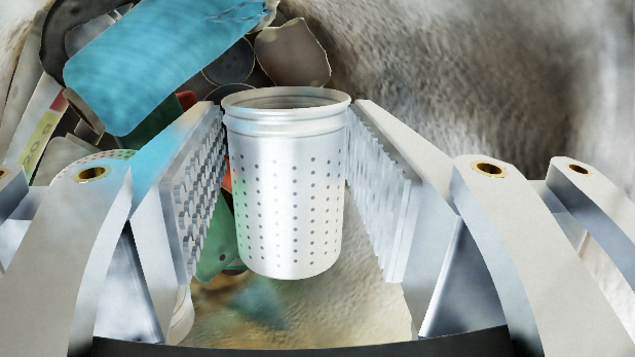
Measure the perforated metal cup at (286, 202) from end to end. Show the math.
Physical size ≈ 6.4 cm
Edge pixels: (286, 86), (286, 279)
Size in the image = 279 - 86 = 193 px
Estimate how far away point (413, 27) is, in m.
0.07
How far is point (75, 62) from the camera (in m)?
0.07
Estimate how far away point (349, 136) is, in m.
0.10
